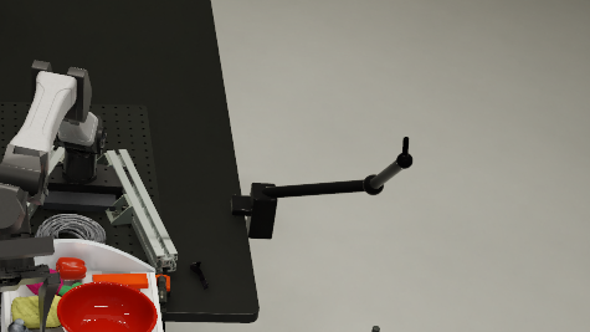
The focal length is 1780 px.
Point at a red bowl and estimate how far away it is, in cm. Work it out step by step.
Location: (123, 326)
Edges: (58, 318), (157, 318)
Size in pixels = 157 - 58 = 99 px
Real size ≈ 15.7 cm
Depth = focal length * real size / size in pixels = 1780 * 15.7 / 99 = 282.3 cm
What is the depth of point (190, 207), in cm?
336.9
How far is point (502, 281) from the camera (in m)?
4.444
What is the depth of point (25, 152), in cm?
281.5
